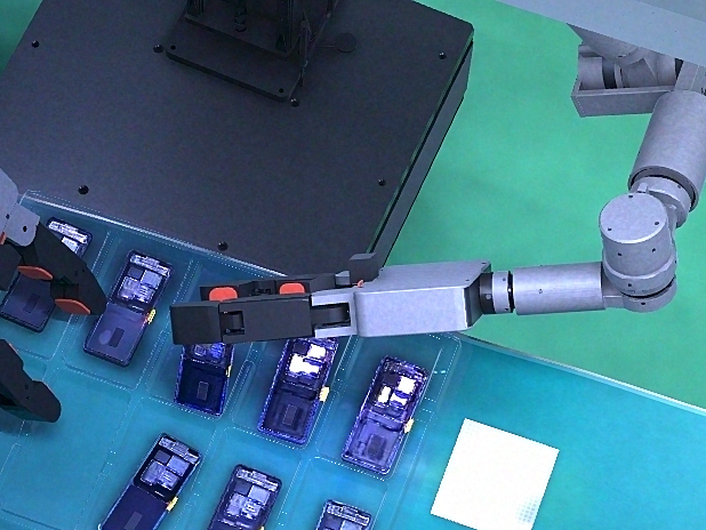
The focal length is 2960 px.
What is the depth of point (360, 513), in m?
3.03
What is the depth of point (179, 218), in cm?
362.2
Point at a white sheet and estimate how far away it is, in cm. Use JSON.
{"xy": [496, 470], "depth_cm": 307.1}
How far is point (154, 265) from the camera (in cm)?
313.2
